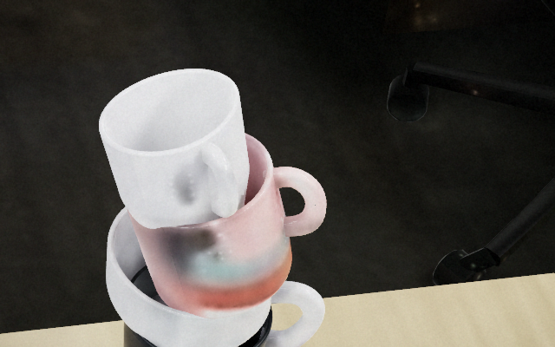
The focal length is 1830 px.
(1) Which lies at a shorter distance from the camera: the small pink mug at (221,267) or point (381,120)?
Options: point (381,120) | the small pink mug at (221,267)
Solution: the small pink mug at (221,267)
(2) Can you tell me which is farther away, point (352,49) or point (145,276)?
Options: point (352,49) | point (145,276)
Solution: point (352,49)
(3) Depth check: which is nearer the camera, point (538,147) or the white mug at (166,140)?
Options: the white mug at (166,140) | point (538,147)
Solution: the white mug at (166,140)
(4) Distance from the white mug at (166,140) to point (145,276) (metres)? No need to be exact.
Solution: 0.1 m.
